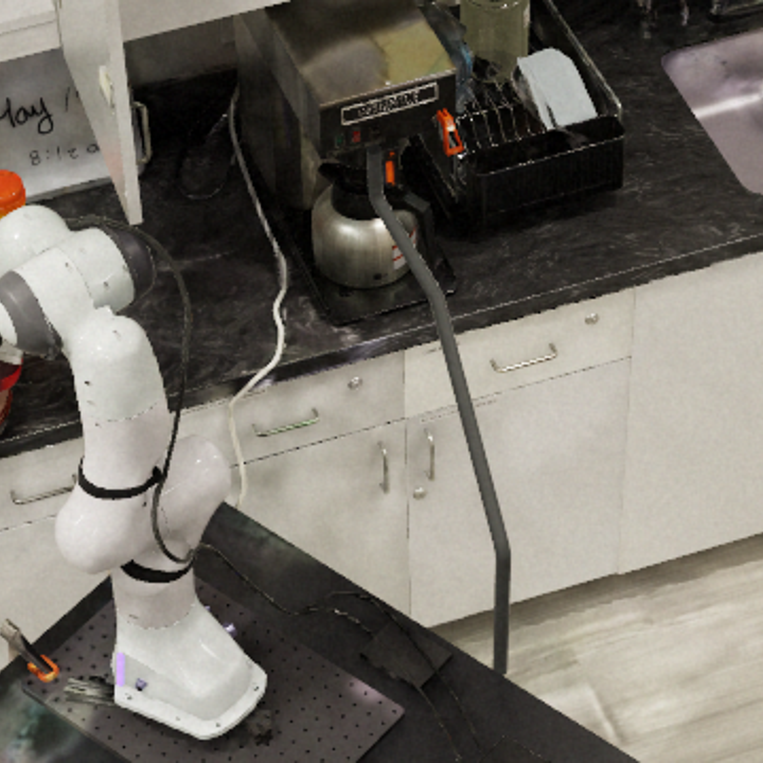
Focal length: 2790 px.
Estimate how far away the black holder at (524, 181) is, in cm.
442.3
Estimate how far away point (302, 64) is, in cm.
410.5
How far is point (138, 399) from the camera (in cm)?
348.9
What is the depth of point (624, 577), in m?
5.08
